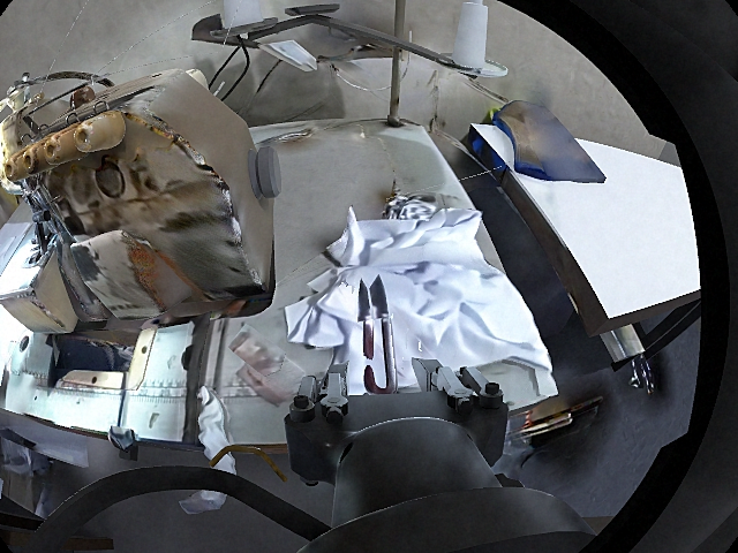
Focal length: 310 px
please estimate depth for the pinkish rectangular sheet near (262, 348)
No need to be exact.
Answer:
24 centimetres.
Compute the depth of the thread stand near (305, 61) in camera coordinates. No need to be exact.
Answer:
37 centimetres.
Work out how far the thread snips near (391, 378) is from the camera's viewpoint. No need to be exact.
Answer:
22 centimetres.
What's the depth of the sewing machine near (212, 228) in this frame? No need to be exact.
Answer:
21 centimetres.
